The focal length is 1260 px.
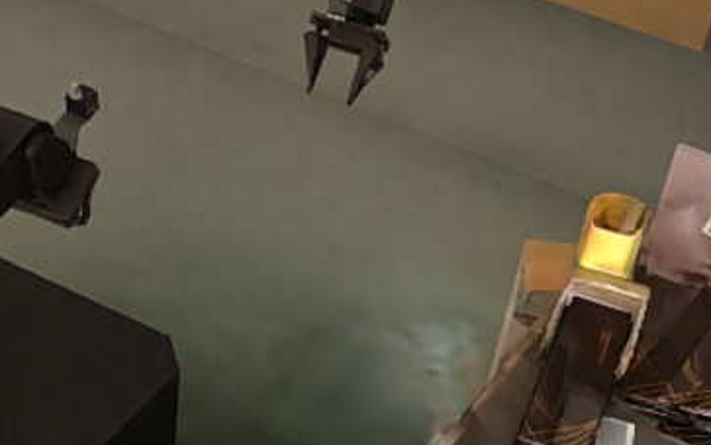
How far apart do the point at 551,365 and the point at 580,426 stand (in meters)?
0.101

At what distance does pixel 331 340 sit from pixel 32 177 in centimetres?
141.8

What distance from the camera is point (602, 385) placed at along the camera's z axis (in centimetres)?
151.4

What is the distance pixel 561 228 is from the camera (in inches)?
117.46

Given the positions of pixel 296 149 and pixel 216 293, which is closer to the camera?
pixel 216 293

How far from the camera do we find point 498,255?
2861 mm

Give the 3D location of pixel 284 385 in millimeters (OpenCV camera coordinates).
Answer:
(-137, 314, 2424)

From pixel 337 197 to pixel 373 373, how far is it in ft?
1.996

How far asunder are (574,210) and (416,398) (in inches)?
32.41

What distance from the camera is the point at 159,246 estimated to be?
107.41 inches

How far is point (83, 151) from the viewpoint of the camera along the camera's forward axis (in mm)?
2989

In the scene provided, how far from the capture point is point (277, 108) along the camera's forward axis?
3267 millimetres

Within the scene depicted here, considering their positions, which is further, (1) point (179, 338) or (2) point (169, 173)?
(2) point (169, 173)

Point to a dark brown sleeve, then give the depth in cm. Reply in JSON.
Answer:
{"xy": [684, 336], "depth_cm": 162.3}

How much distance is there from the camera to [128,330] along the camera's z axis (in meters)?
2.115

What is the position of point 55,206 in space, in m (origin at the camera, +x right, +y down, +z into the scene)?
(-0.300, -0.016, 1.247)

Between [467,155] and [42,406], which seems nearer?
[42,406]

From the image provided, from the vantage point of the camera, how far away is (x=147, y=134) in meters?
3.089

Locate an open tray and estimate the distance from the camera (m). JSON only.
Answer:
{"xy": [614, 291], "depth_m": 1.621}
